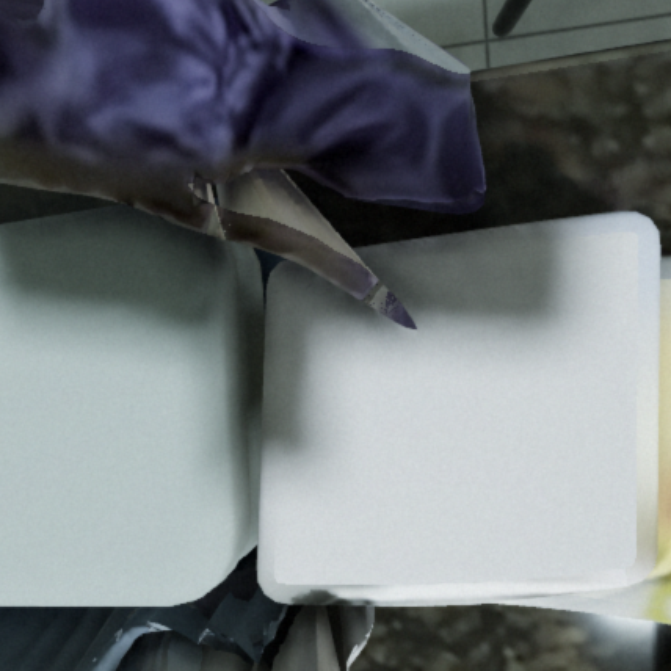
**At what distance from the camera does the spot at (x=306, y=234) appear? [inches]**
6.5 inches.

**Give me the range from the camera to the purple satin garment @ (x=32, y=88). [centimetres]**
15.8 centimetres.

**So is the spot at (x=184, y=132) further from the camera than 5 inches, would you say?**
Yes.

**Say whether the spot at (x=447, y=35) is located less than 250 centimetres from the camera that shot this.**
Yes.

